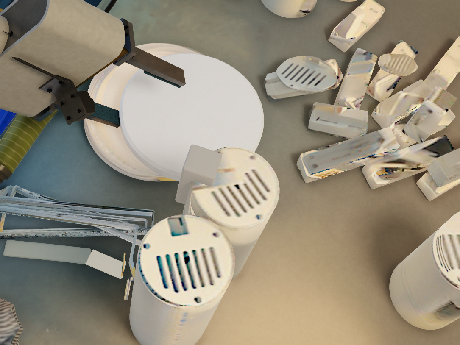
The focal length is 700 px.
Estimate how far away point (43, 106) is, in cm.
71.2
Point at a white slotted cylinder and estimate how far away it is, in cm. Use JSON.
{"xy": [173, 301], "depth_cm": 56.8}
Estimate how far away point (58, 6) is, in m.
0.602
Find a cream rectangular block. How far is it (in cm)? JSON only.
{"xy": [356, 84], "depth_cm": 90.6}
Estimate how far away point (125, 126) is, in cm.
79.2
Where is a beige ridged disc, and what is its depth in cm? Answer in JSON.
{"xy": [387, 63], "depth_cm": 92.8}
